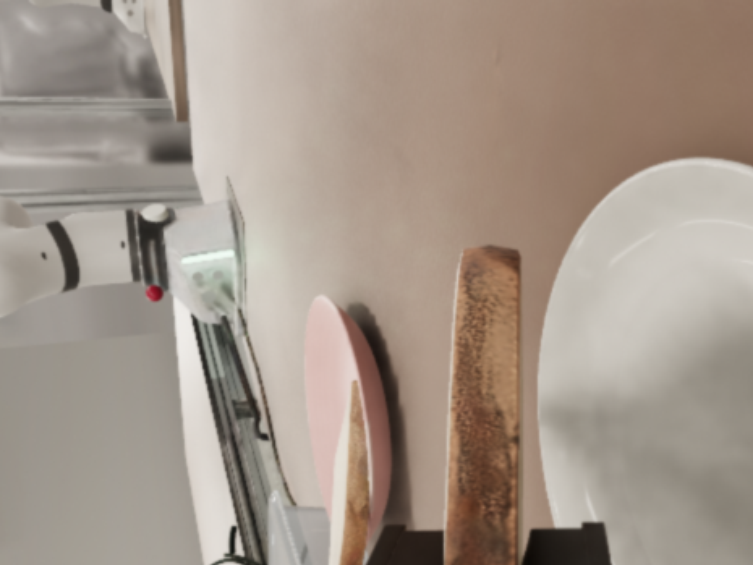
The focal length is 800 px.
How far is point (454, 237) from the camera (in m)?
0.44
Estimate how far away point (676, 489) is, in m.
0.27
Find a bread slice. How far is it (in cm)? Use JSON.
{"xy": [478, 436], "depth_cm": 15.5}
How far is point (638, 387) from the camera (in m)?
0.28
